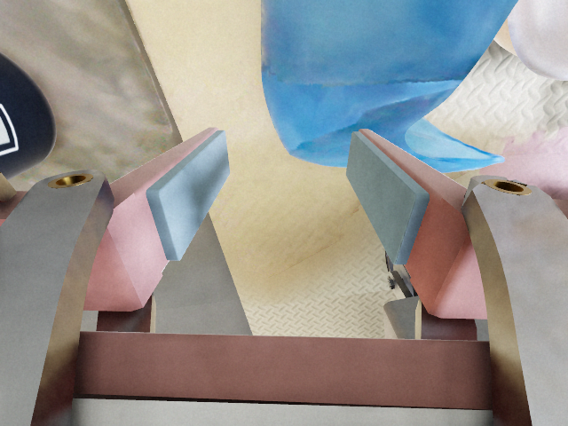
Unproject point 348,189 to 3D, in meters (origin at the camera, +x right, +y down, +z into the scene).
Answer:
(0.121, -0.044, 0.451)

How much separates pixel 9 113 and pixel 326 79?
400mm

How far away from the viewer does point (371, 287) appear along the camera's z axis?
58.7 cm

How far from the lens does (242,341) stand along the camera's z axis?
21mm

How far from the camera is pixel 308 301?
0.604 meters

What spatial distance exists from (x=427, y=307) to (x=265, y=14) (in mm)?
334

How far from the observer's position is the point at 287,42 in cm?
27.5

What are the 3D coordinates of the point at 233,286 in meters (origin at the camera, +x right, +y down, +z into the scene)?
(-0.123, 0.179, 0.588)

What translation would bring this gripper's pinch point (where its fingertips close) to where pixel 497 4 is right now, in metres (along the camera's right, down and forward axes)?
(0.177, -0.147, 0.094)

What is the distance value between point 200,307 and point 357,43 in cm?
63.5

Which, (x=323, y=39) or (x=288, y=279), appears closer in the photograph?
(x=323, y=39)

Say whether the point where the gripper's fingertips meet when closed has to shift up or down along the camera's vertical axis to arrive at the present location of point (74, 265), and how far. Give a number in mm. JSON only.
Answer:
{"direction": "down", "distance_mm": 33}

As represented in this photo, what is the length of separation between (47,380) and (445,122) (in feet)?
1.638

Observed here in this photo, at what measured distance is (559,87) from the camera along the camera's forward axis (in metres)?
0.375

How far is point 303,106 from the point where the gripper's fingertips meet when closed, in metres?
0.230

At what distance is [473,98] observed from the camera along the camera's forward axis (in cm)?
37.9

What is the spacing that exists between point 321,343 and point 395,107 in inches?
12.36

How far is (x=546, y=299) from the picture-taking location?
0.064ft

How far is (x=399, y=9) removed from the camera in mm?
222

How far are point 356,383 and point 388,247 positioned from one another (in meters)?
0.048

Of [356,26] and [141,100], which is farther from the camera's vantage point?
[141,100]

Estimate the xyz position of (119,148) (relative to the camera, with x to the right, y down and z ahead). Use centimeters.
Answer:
(-28.2, -11.0, 41.2)

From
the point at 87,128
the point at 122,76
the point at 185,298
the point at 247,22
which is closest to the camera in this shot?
the point at 247,22

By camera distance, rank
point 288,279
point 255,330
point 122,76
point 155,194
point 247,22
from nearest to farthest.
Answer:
point 155,194
point 247,22
point 122,76
point 288,279
point 255,330

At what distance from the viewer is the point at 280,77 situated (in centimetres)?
30.0

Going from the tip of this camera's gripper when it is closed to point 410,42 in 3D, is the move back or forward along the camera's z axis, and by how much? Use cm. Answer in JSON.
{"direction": "forward", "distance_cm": 12.5}
